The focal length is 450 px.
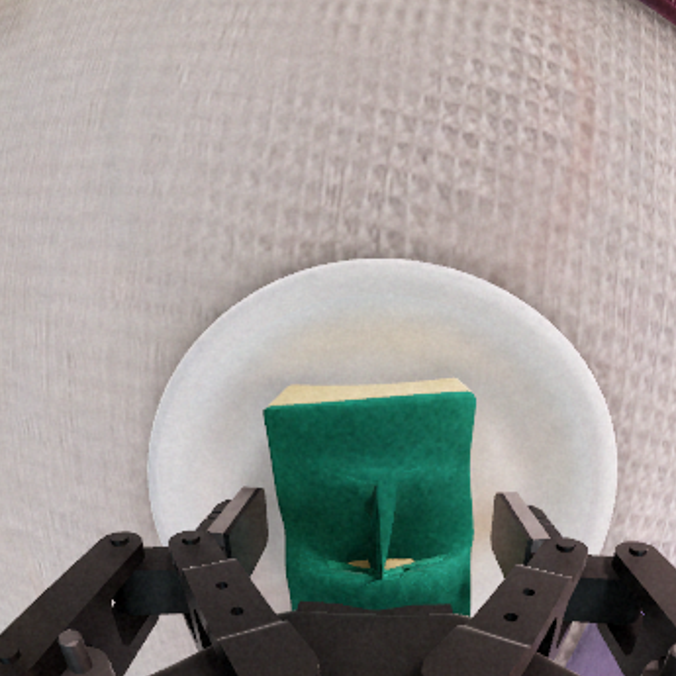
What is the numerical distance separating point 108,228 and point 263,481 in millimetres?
116

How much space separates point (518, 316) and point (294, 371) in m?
0.077

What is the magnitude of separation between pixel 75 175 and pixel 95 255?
3.9 cm

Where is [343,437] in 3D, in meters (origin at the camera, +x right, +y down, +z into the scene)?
(0.001, 0.027, 0.120)

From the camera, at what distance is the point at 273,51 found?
0.499 feet

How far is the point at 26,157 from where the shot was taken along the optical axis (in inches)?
6.58

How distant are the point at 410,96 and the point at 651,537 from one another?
8.10 inches

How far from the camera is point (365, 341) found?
150 mm

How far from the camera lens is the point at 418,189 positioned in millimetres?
150

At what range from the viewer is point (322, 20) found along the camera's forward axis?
14.9 centimetres

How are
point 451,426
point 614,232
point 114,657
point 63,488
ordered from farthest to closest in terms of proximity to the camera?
1. point 63,488
2. point 614,232
3. point 451,426
4. point 114,657

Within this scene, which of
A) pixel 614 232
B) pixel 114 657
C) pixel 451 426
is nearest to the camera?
pixel 114 657

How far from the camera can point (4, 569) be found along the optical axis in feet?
0.602

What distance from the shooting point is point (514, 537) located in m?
0.111

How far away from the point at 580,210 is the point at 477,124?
0.050 metres

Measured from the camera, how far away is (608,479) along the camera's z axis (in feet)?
0.443

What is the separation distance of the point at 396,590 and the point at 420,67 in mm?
179

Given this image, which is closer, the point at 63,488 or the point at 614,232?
the point at 614,232

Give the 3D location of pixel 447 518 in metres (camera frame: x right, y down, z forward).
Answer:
(0.033, 0.055, 0.127)

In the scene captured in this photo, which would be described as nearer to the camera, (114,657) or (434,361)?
(114,657)

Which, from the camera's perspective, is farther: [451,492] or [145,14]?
[145,14]

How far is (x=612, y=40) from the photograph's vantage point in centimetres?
13.7

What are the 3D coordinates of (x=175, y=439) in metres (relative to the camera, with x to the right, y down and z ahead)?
(-0.059, 0.035, 0.152)
